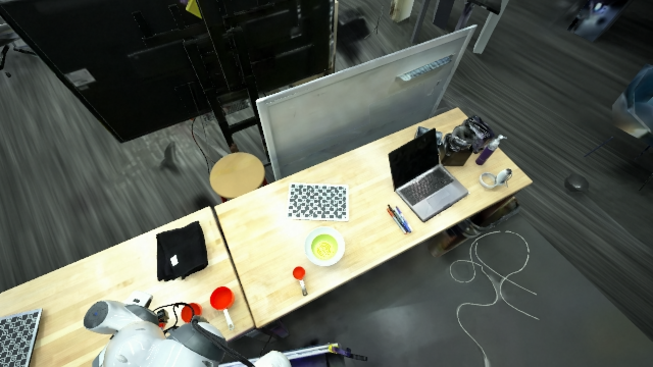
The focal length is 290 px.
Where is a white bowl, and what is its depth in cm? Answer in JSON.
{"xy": [313, 232], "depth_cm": 129.5}
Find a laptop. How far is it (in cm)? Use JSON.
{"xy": [420, 191], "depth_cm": 146.8}
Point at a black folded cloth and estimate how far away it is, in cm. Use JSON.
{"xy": [191, 256], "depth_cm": 123.9}
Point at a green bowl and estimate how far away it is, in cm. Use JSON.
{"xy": [322, 246], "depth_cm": 130.4}
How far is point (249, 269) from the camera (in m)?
1.27
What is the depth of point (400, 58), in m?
1.44
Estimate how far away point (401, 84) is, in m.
1.62
